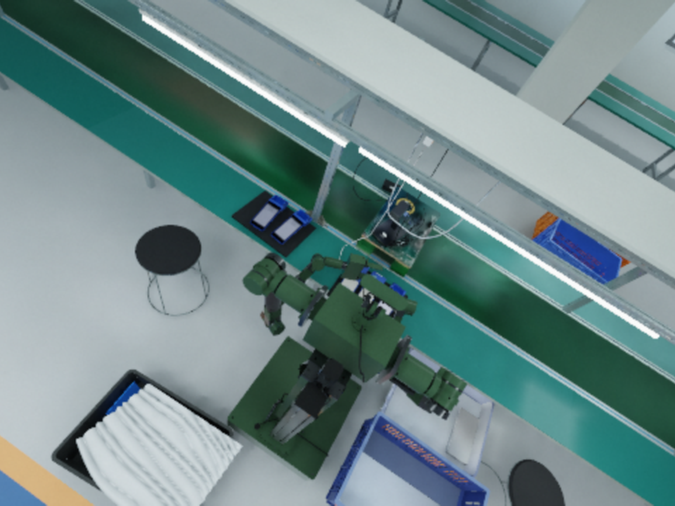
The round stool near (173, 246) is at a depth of 6 ft.
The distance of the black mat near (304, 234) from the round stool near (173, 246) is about 2 ft.
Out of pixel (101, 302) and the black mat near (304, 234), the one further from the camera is pixel (101, 302).
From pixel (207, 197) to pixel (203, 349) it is 3 ft.
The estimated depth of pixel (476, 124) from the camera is 4 ft.
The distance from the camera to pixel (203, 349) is 7 ft.
